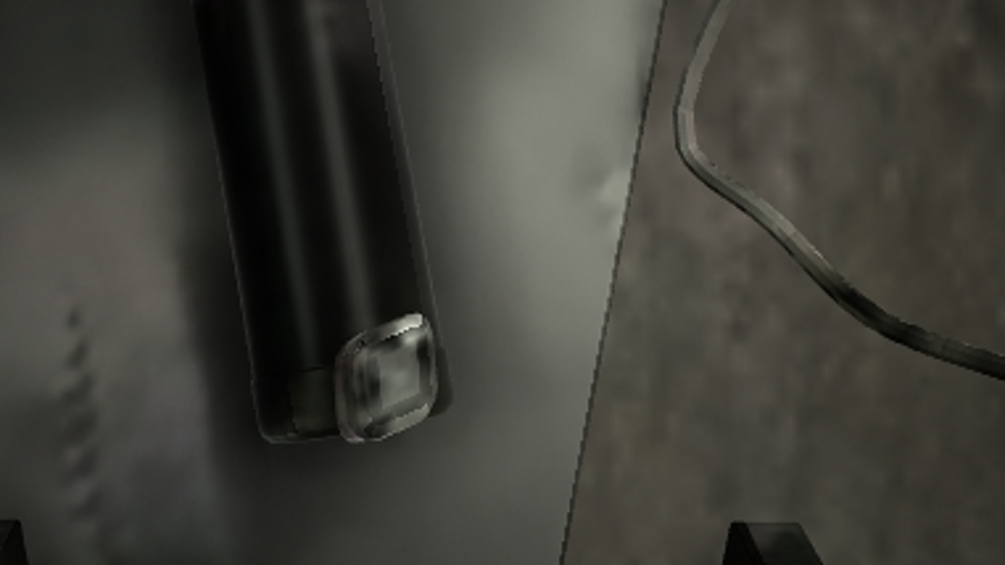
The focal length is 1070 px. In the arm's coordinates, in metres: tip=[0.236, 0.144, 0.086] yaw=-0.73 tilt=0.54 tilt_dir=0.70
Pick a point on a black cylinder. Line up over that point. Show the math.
Black cylinder: pixel (344, 376)
Going straight down, the gripper lands at: (328, 475)
Error right in the image ≈ 0.001 m
Error up in the image ≈ 0.021 m
Image right, in the arm's axes = (cos(yaw), sin(yaw)) = (cos(-0.73), sin(-0.73)) = (0.745, -0.667)
Image up, in the arm's axes = (-sin(yaw), cos(yaw)) = (0.667, 0.745)
Move = error right * image right + error up * image up = 0.001 * (0.745, -0.667) + 0.021 * (0.667, 0.745) = (0.015, 0.015) m
Target = tip + move = (0.236, 0.144) + (0.015, 0.015) = (0.251, 0.159) m
Distance to move = sqrt(0.015^2 + 0.015^2) = 0.021 m
Lined up already (within 0.02 m)? 0.021 >= 0.02, so no
